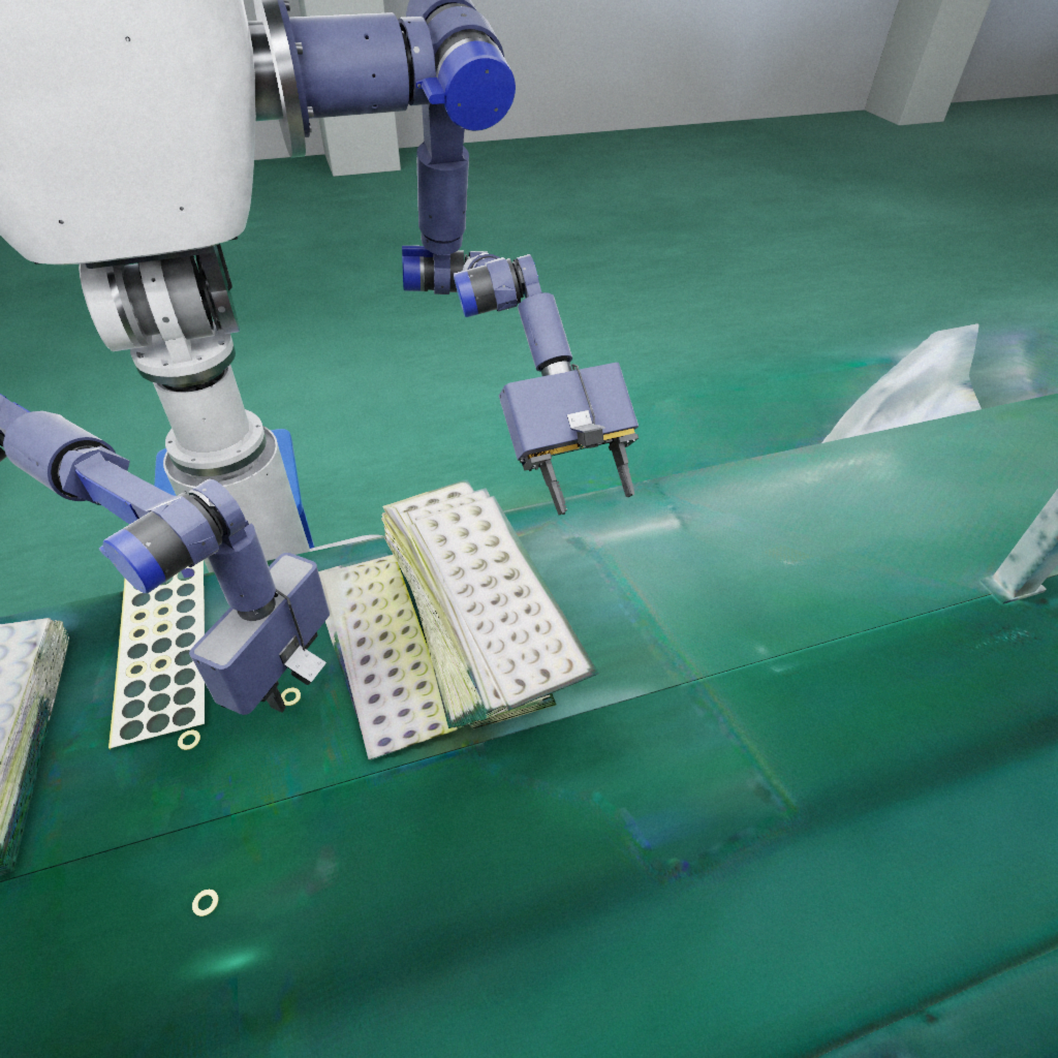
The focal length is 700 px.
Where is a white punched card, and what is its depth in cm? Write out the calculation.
Pixel: (483, 555)
Opposite edges: (463, 618), (542, 578)
Span in pixels = √((542 − 463)² + (618 − 578)²) = 89 px
True span ≈ 10.5 cm
Depth = focal length × true span ÷ span in pixels = 700 × 10.5 ÷ 89 = 82.6 cm
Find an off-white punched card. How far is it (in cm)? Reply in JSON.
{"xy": [368, 612], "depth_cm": 92.7}
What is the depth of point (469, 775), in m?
0.782
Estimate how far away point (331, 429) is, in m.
2.419
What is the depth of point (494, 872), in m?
0.710
